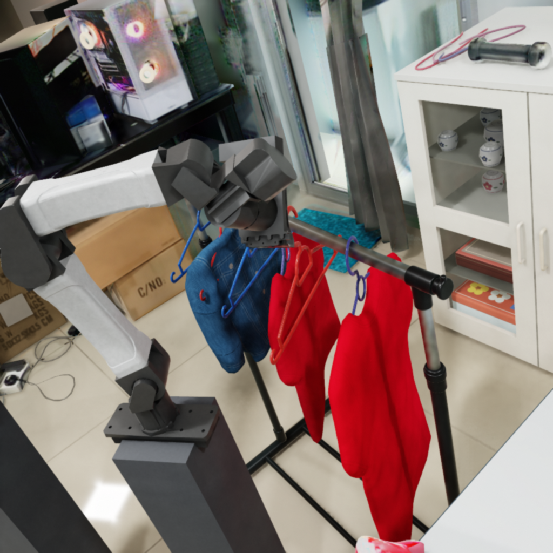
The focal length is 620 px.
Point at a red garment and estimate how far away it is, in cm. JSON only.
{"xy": [372, 344], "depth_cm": 103.8}
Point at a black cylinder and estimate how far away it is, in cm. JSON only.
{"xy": [480, 46], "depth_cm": 153.6}
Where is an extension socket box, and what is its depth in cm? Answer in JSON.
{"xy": [21, 369], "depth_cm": 258.5}
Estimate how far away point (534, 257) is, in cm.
166.2
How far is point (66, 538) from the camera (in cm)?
143.5
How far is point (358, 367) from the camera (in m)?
0.987
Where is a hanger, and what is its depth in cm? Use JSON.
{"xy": [282, 325], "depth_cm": 96.8}
